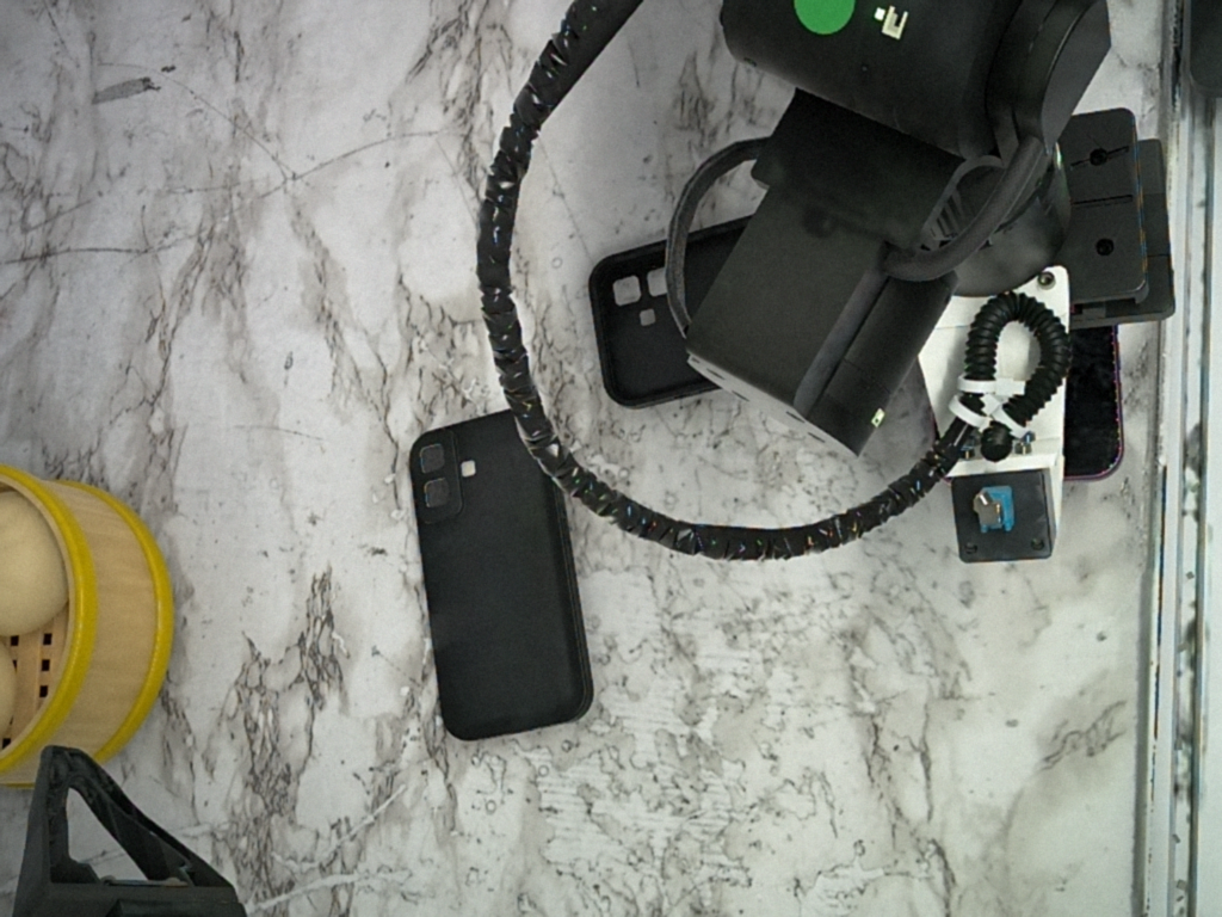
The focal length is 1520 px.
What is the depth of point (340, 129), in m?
0.799
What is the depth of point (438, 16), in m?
0.789
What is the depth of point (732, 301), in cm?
40.5
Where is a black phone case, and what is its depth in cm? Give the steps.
Pixel: (492, 591)
Edge pixels: (474, 418), (522, 732)
Size in the image = √((522 - 474)² + (732 - 418)²) = 318 px
Physical size ≈ 15.0 cm
Depth = focal length × physical size / size in the image = 1520 × 15.0 / 318 = 71.7 cm
